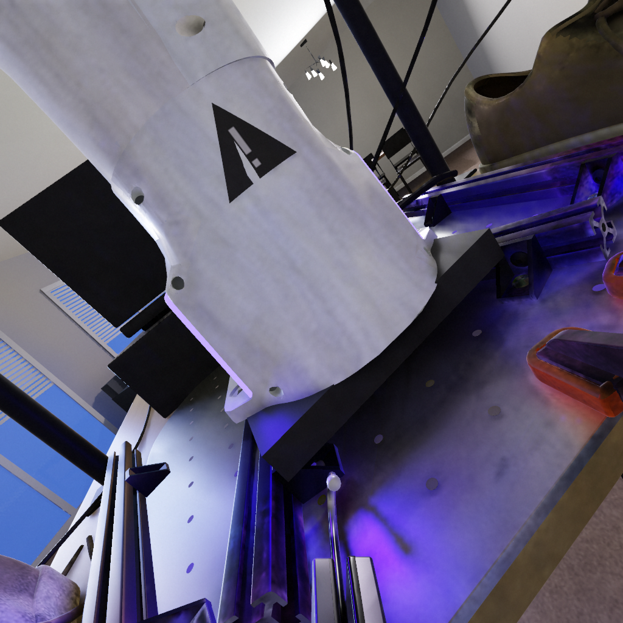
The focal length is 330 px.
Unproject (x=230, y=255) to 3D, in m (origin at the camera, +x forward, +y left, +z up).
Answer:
(0.154, 0.038, 0.026)

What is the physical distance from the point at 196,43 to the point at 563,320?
0.20 metres

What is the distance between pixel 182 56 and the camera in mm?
133

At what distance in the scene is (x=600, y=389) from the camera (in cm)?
10.8

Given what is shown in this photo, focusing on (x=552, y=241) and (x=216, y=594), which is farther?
(x=552, y=241)

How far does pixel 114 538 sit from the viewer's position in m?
0.21

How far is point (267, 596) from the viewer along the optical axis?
111 mm

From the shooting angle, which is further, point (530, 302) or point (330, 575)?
point (530, 302)

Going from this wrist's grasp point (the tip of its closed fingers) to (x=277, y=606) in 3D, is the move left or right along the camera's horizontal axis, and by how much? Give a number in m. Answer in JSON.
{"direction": "left", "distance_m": 0.022}

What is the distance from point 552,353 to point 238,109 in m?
0.16

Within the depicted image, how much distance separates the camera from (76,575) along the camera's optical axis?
27.4cm

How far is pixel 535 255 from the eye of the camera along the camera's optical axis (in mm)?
179

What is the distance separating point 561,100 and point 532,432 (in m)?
0.27

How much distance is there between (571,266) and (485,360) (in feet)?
0.24

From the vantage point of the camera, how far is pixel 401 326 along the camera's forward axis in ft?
0.52

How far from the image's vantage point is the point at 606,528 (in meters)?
0.74

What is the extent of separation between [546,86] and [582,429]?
276mm

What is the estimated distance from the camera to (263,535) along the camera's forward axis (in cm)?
13.2

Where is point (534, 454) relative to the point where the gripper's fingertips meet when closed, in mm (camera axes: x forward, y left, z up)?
(10, -69, 35)

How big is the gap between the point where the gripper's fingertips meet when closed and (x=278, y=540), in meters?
0.03

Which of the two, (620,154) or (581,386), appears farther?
(620,154)

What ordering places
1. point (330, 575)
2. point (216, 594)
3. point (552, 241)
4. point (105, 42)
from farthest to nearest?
point (552, 241), point (216, 594), point (105, 42), point (330, 575)

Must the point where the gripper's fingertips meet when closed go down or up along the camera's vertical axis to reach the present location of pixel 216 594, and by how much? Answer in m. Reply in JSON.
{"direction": "down", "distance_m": 0.049}

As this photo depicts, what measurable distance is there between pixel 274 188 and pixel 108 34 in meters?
0.08

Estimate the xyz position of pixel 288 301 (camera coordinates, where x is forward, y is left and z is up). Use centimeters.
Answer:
(15.7, 1.1, 0.5)

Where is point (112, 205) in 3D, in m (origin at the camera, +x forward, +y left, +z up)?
(0.504, 0.302, 0.161)

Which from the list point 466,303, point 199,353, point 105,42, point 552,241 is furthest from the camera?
point 199,353
